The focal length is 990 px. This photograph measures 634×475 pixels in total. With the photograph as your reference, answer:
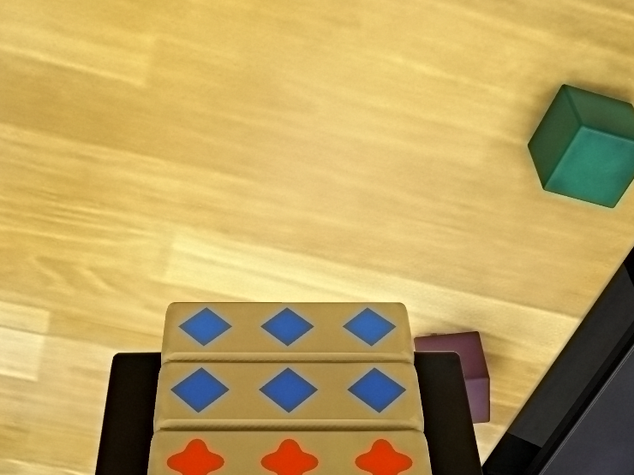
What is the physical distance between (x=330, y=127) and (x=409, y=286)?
77 mm

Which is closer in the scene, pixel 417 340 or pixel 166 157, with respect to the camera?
pixel 166 157

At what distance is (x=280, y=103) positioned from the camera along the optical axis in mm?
317

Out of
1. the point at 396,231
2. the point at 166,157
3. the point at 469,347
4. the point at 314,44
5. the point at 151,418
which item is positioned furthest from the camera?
the point at 469,347

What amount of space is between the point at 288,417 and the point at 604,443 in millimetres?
355

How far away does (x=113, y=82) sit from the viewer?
0.31m

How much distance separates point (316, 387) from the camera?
4.39 inches

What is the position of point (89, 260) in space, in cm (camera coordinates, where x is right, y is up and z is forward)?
(-8.3, -0.8, 35.6)

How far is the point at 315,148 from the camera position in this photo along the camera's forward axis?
32.9 centimetres

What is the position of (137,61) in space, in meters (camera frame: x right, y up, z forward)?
(-0.056, 0.055, 0.305)

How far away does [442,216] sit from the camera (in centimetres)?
34.9

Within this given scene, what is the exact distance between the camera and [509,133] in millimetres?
328

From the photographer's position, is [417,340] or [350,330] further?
[417,340]

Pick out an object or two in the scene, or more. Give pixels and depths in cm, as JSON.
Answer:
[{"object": "green cube", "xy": [580, 134], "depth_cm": 29.8}]

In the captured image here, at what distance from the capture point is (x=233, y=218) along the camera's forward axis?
34.6 centimetres

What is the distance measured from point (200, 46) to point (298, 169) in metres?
0.06

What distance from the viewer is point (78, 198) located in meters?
0.34

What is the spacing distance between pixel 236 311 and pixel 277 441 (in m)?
0.02
